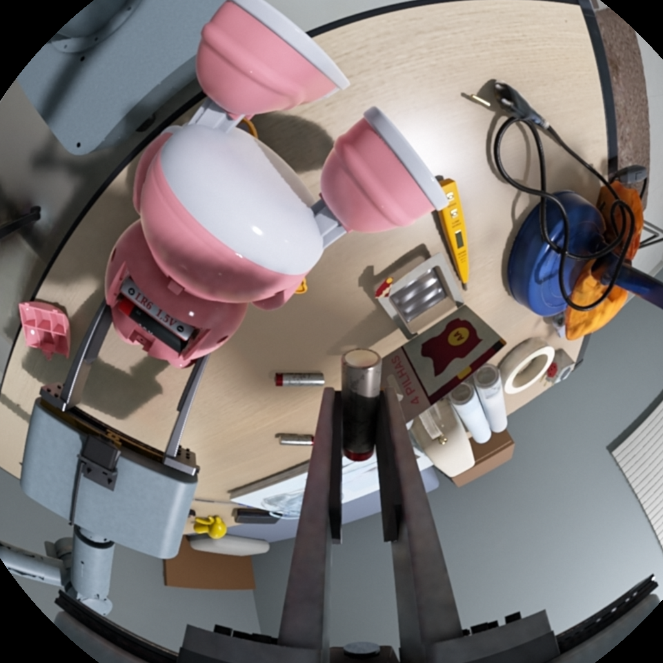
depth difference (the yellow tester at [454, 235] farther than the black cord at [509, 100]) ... 0.082 metres.
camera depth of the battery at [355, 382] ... 0.094 metres.
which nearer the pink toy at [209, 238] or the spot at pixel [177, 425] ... The pink toy at [209, 238].
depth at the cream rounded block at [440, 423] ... 0.372 metres.
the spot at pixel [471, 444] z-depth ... 1.536 metres.
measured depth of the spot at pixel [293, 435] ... 0.366 metres.
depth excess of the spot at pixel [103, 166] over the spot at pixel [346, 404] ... 0.526 metres.
